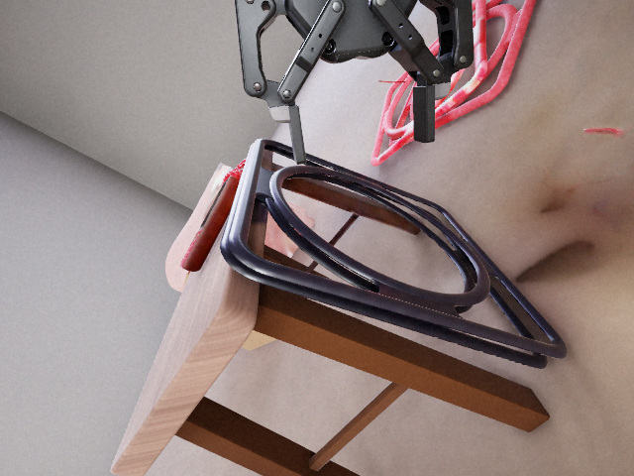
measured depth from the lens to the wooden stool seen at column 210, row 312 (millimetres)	236
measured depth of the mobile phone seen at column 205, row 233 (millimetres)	405
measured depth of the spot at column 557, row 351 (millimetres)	308
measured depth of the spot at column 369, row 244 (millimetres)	757
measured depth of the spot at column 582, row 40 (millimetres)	501
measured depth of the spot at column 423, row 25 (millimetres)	1150
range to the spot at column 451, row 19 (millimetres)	227
